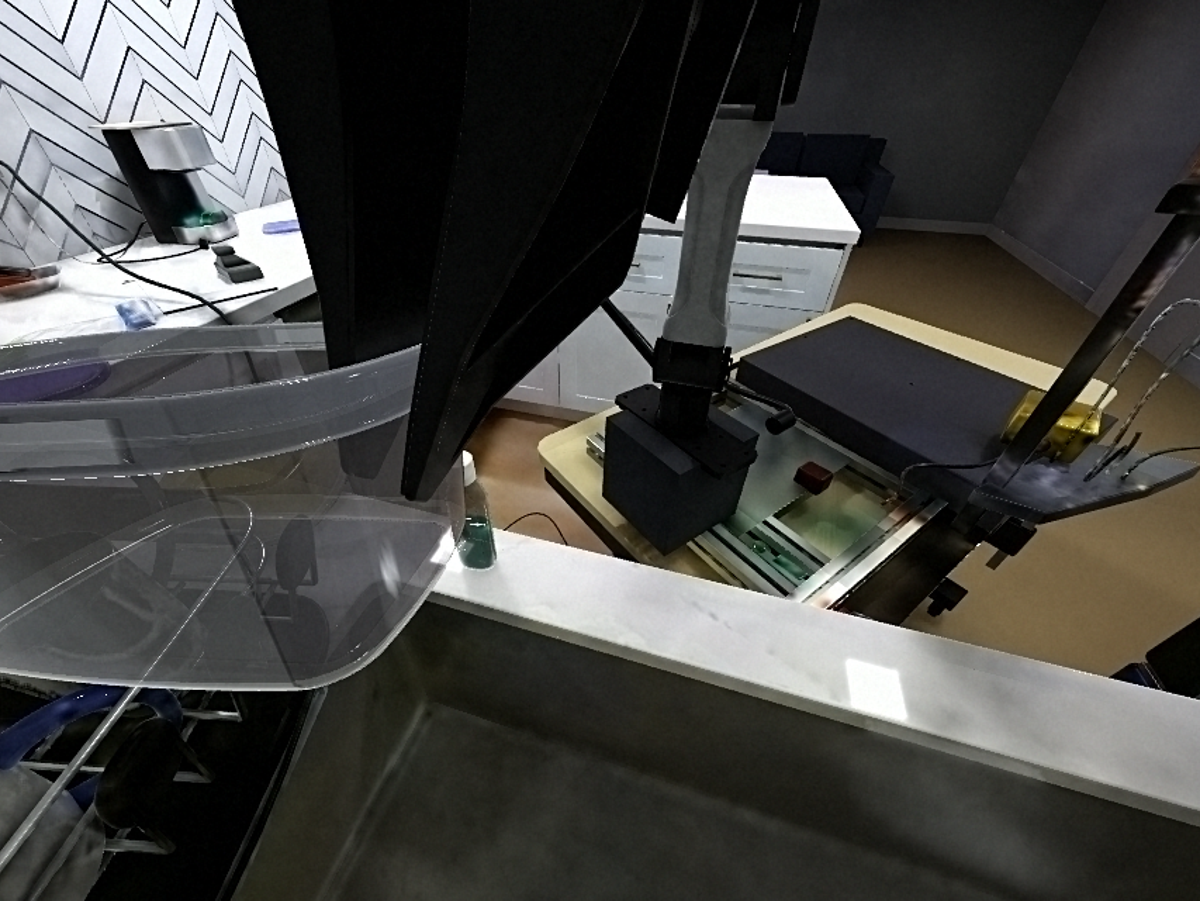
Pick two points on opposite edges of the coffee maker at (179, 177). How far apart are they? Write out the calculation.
Actual size ≈ 22.0 cm
Opposite edges: (135, 199), (215, 160)
Size in the image = √((215 − 135)² + (199 − 160)²) = 89 px
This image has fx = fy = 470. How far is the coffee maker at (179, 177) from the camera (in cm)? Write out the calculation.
Distance = focal length × actual size ÷ size in the image = 470 × 22.0 ÷ 89 = 116.2 cm
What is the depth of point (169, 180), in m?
1.18
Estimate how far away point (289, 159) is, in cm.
6.9
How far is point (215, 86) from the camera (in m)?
1.39
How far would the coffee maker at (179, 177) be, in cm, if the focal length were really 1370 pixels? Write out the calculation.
Distance = focal length × actual size ÷ size in the image = 1370 × 22.0 ÷ 89 = 338.7 cm
